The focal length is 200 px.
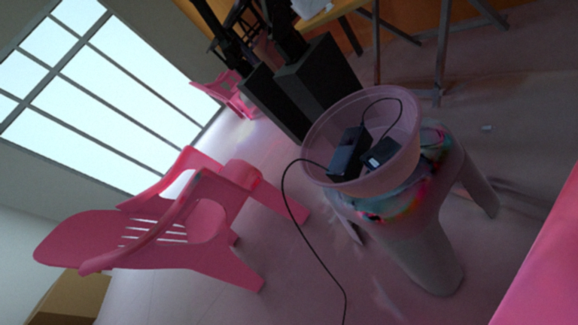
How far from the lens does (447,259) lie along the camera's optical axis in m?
0.404

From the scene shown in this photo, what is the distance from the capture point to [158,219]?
85.6 centimetres

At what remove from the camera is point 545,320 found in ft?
0.267

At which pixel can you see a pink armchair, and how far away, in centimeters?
(237, 179), 81.6 centimeters

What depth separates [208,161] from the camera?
95.3cm

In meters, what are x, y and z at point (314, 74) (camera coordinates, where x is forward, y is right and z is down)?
(0.508, 0.066, -0.226)

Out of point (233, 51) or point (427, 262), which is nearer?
point (427, 262)

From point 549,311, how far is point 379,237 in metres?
0.335

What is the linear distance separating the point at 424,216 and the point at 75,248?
0.894 meters

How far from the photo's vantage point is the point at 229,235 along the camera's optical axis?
3.529 ft

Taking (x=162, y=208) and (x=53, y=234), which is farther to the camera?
(x=162, y=208)

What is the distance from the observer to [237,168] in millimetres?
875

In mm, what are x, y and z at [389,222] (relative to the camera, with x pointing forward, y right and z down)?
(346, 175, 104)

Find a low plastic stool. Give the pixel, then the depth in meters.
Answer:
(415, 232), 0.353 meters

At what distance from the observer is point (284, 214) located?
791 millimetres

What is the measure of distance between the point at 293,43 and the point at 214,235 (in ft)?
2.055

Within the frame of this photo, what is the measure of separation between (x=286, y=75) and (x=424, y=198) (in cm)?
41.8

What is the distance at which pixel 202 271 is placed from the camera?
66.6 centimetres

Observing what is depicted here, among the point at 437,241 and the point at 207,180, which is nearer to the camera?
the point at 437,241
